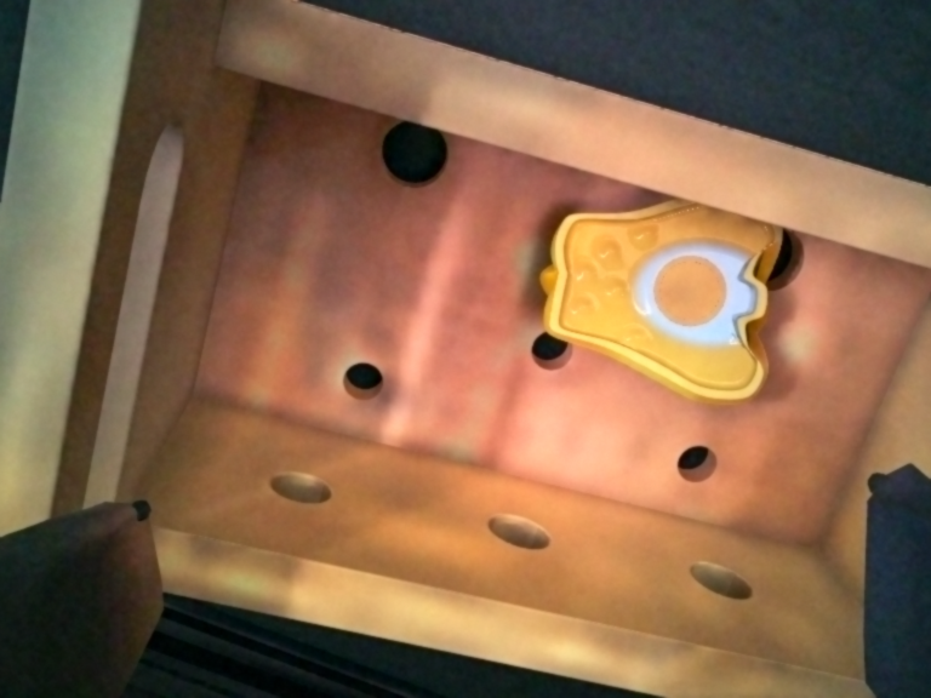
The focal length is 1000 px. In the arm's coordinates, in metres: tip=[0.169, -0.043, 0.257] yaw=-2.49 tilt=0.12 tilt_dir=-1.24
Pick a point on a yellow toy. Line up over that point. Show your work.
Yellow toy: at (617, 284)
Spot straight below the gripper: (449, 224)
Error right in the picture ≈ 0.039 m
Error up in the picture ≈ -0.011 m
Picture right, in the arm's axes = (cos(yaw), sin(yaw)) = (cos(-2.49), sin(-2.49)) = (-0.795, -0.606)
Picture up, in the arm's axes = (-sin(yaw), cos(yaw)) = (0.606, -0.795)
Move = error right * picture right + error up * picture up = 0.039 * (-0.795, -0.606) + (-0.011) * (0.606, -0.795) = (-0.038, -0.015) m
New position = tip + move = (0.169, -0.043) + (-0.038, -0.015) = (0.131, -0.058) m
Length of the move = sqrt((-0.038)^2 + (-0.015)^2) = 0.041 m
Lined up before the move (within 0.02 m)? 0.041 >= 0.02, so no
